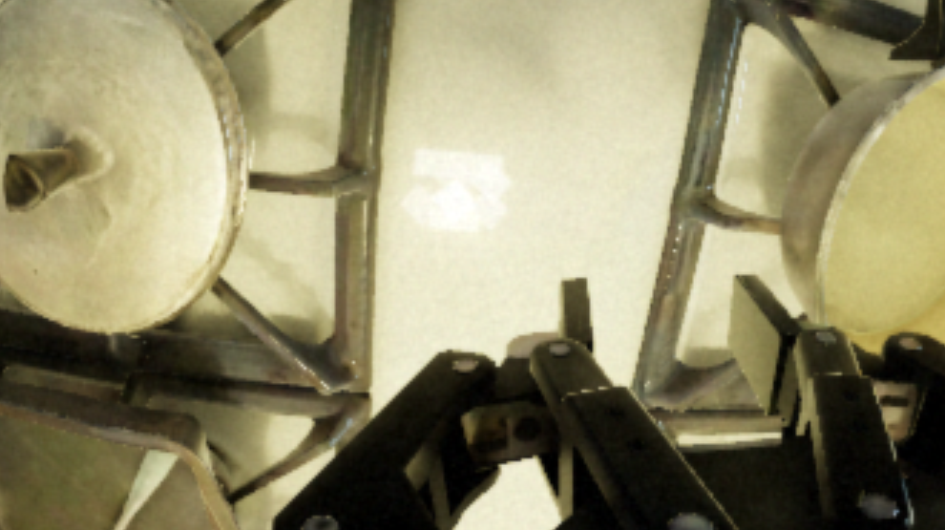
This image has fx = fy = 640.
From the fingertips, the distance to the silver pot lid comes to 0.222 m.
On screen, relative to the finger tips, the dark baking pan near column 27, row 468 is lower.
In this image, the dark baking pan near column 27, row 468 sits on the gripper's left.
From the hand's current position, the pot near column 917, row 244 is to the right.
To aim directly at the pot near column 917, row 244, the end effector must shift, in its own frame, down.
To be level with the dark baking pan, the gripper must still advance 0.056 m.
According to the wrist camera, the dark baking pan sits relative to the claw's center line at 0.146 m down.
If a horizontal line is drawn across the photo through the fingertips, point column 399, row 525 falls below it.
